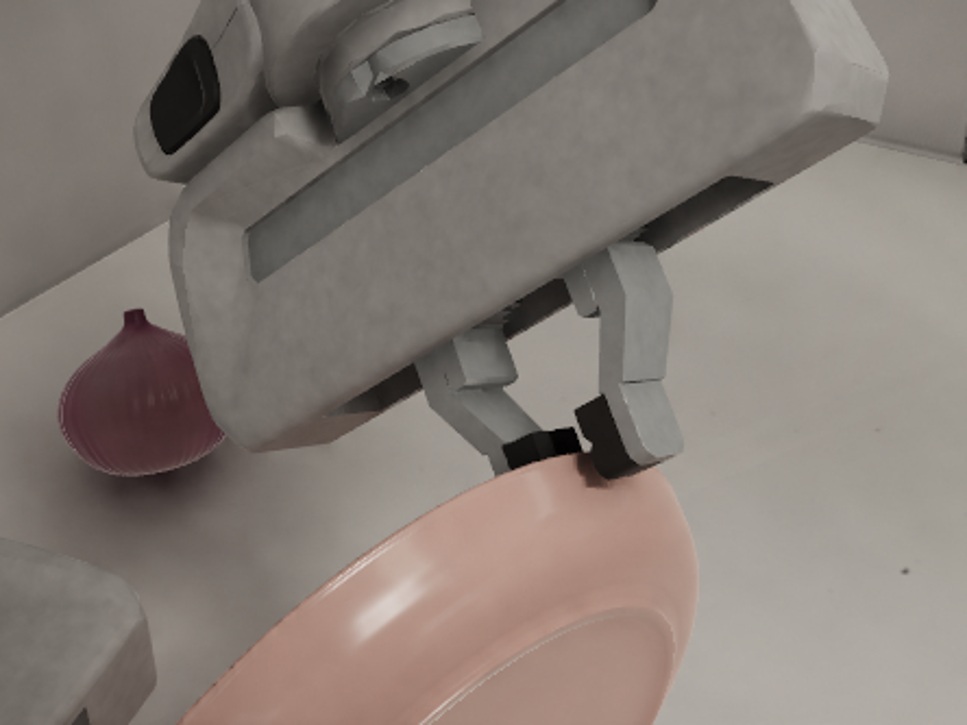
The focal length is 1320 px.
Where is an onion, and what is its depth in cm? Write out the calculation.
Position in the image: (116, 397)
Endpoints: (106, 344), (159, 472)
Size in the image = sqrt((159 - 106)^2 + (472 - 344)^2) = 139 px
Actual size ≈ 6.0 cm
Distance from the camera = focal length * actual size / size in the image = 1320 * 6.0 / 139 = 57.0 cm
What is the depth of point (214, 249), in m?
0.359
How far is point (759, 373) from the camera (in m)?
0.672
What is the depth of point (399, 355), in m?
0.324
